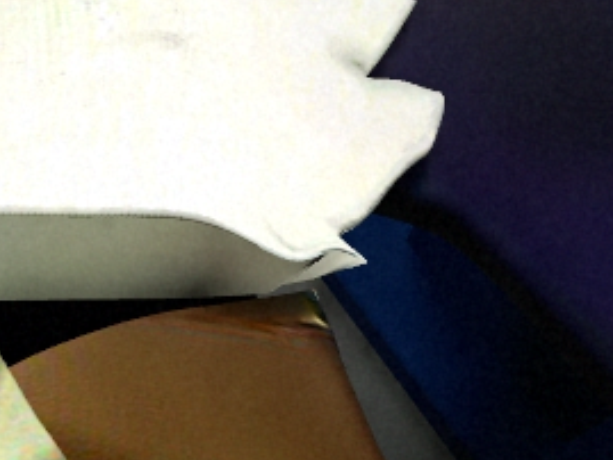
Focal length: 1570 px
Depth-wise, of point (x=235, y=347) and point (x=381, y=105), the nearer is point (x=235, y=347).
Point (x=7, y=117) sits ninety-eight centimetres from the camera.
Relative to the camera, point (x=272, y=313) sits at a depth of one hundred five centimetres.
